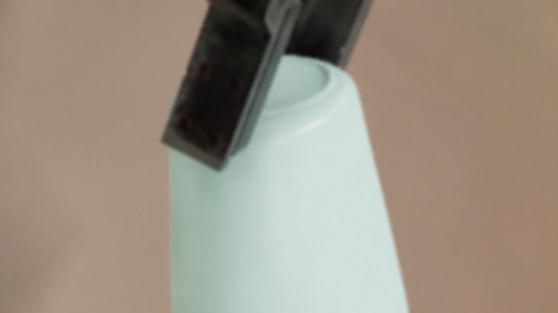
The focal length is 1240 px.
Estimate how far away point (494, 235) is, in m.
0.781
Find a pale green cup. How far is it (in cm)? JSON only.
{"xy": [325, 266], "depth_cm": 36.2}
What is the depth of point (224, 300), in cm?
36.5
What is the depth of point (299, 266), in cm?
36.0
